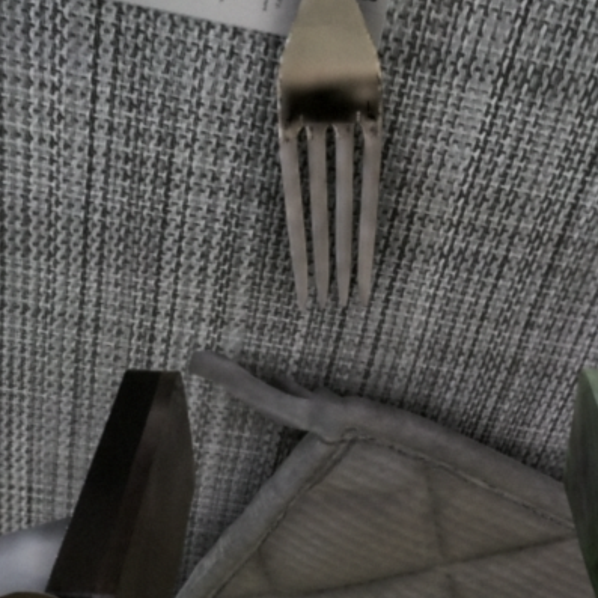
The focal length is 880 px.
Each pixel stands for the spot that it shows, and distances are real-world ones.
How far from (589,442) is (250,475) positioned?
160 mm

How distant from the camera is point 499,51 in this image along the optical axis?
0.188 metres

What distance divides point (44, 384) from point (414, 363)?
0.100 m

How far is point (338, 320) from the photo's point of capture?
0.228 m

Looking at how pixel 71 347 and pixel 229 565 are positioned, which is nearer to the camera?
pixel 71 347

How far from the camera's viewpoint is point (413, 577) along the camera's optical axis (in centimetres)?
26.1

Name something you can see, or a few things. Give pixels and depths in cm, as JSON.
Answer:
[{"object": "silver fork", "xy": [332, 79], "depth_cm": 19.1}]

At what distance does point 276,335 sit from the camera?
231 millimetres

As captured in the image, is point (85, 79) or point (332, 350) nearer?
point (85, 79)

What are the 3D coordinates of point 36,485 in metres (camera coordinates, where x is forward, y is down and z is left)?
(0.262, 0.055, 0.076)

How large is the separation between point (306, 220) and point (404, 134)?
3.2 centimetres

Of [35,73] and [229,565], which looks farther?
[229,565]

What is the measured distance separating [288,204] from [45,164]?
5.7 centimetres

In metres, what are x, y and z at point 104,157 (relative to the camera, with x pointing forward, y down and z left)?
(0.205, -0.032, 0.044)

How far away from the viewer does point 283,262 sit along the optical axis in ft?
0.718

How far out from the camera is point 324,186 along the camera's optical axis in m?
0.199

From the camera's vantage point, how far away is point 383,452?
0.240 m

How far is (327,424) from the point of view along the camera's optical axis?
0.768ft
